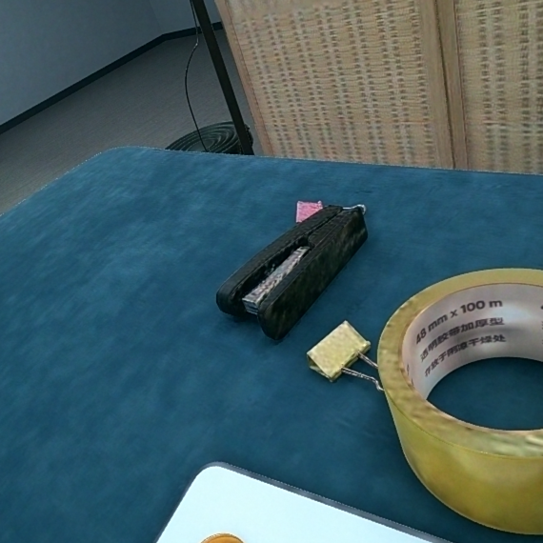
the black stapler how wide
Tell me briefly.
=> I'd put it at 5.3cm.
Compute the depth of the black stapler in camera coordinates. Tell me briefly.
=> I'd say 34.4cm.
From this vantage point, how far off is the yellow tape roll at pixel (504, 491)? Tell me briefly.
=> About 18.0cm from the camera.
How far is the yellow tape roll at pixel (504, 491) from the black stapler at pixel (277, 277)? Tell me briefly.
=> They're about 19.2cm apart.
